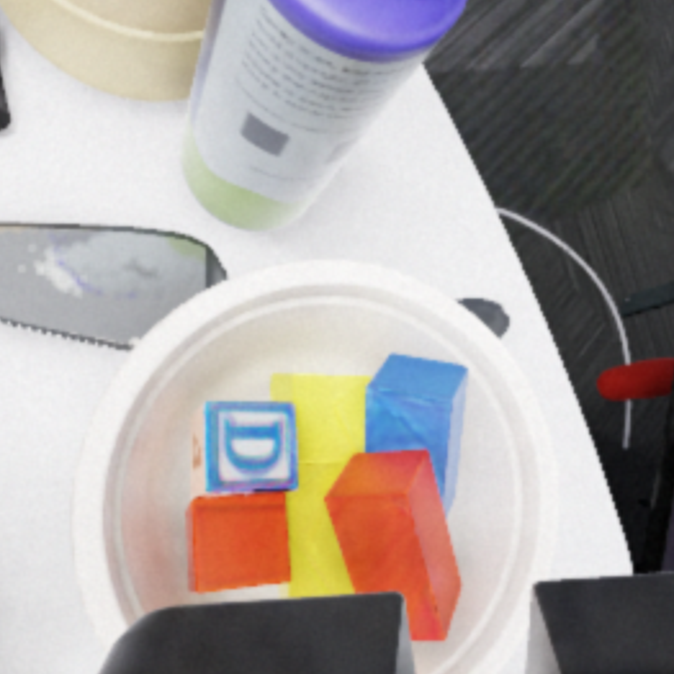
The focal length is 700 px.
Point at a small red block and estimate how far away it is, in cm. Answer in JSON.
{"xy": [230, 544], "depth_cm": 22.0}
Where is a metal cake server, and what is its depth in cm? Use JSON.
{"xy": [109, 299], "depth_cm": 24.0}
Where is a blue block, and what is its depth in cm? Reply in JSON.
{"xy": [415, 412], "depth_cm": 23.0}
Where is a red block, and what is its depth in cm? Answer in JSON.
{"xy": [392, 497], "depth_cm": 21.3}
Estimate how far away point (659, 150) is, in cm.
134.8
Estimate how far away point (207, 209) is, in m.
0.255
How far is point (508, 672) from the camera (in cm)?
30.3
